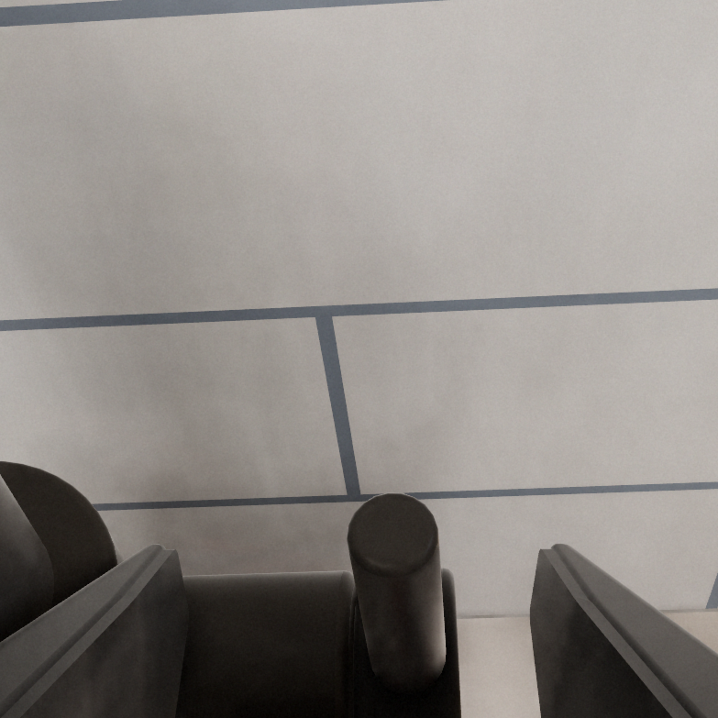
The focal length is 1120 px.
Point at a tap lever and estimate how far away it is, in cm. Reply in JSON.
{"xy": [426, 694], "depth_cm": 10.8}
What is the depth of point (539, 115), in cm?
9.3
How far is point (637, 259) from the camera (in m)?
0.107
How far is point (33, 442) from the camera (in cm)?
13.1
